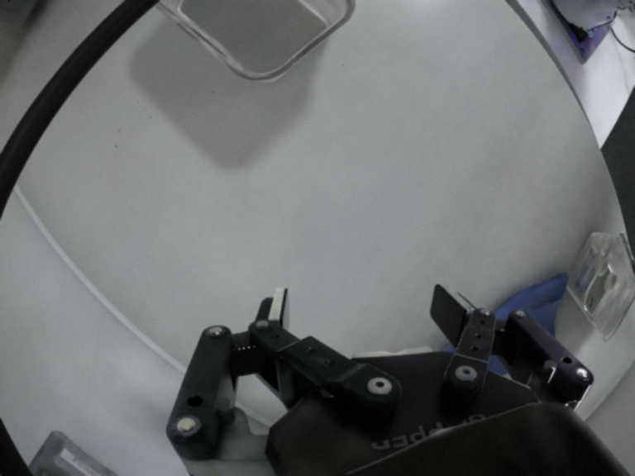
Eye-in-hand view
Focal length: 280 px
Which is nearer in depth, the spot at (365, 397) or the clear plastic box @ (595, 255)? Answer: The spot at (365, 397) and the clear plastic box @ (595, 255) differ in depth, and the closer of them is the spot at (365, 397).
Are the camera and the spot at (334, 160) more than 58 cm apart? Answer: Nope.
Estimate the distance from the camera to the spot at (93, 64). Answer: The z-distance from the camera to the spot at (93, 64) is 3.0 cm.
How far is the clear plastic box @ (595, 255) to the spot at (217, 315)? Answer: The clear plastic box @ (595, 255) and the spot at (217, 315) are 45.4 cm apart.
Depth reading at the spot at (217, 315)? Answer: The estimated depth of the spot at (217, 315) from the camera is 26.7 cm.
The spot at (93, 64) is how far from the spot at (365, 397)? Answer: Straight-line distance, the spot at (365, 397) to the spot at (93, 64): 8.9 cm.
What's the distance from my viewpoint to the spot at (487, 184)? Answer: The range from the camera to the spot at (487, 184) is 23.8 cm.
